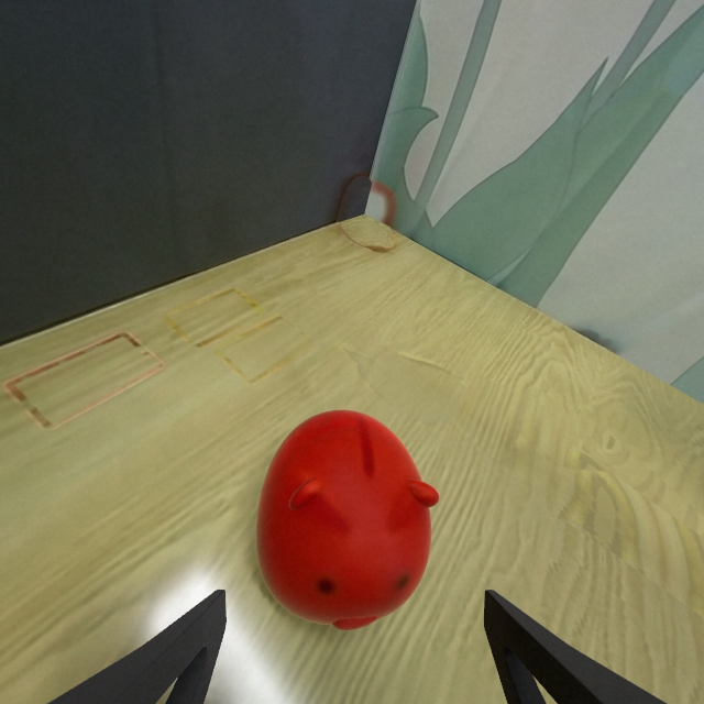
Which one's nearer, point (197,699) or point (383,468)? Point (197,699).
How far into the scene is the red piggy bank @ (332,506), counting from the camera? Approx. 153 millimeters.
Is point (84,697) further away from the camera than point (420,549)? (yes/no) No.
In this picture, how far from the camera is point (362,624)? Approx. 154 millimeters.
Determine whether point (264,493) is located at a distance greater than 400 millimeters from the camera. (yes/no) No.
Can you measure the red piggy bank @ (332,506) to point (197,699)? Approx. 75 millimeters.
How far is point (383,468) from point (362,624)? Approx. 72 millimeters.
